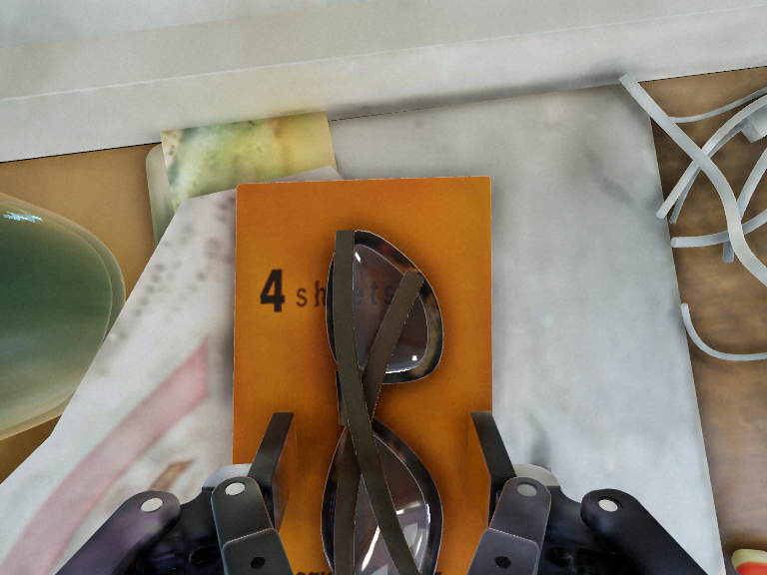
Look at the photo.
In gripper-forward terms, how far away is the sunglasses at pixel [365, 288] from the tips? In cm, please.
1.6

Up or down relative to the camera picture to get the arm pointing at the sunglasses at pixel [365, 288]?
up

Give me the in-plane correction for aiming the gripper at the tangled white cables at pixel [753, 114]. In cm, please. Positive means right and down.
+16.0, -11.1

